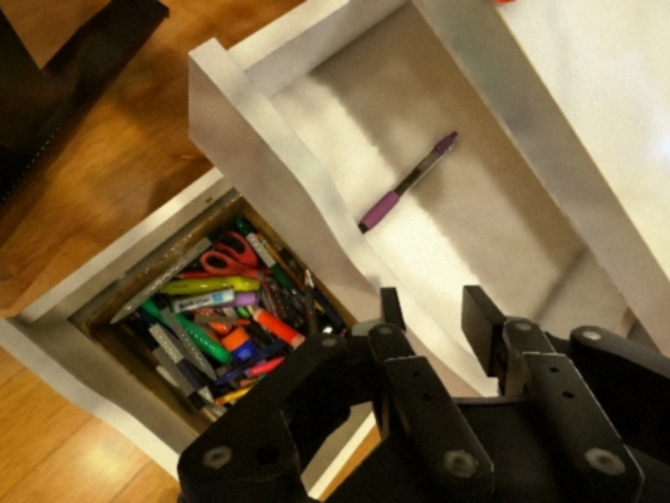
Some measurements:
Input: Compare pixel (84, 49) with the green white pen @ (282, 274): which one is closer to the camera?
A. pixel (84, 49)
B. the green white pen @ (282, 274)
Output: B. the green white pen @ (282, 274)
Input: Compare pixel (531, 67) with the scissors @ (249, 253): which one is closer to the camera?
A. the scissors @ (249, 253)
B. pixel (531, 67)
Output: B. pixel (531, 67)
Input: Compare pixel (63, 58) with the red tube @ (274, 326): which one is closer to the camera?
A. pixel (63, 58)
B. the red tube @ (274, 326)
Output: B. the red tube @ (274, 326)
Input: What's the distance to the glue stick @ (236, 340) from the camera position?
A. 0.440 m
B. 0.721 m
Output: A. 0.440 m
